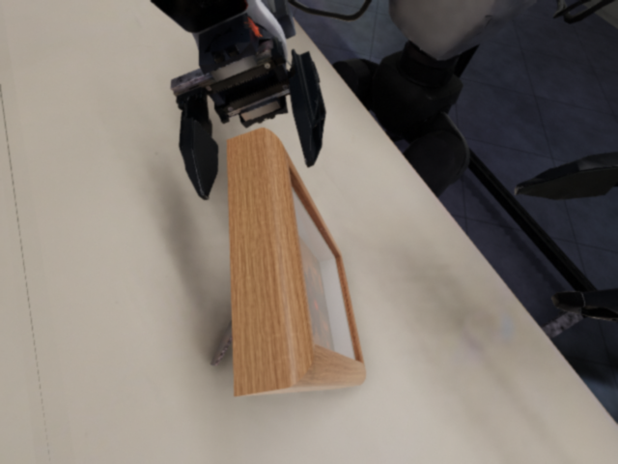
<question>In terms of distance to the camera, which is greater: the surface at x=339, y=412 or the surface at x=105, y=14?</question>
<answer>The surface at x=105, y=14, by depth.</answer>
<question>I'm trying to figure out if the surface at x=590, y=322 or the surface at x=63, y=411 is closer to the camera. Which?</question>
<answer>Going with the surface at x=63, y=411.</answer>
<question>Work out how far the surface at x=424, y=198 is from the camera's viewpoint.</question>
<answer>I'd say 14.5 in.</answer>
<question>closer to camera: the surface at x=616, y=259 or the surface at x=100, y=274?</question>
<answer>I'd say the surface at x=100, y=274.</answer>
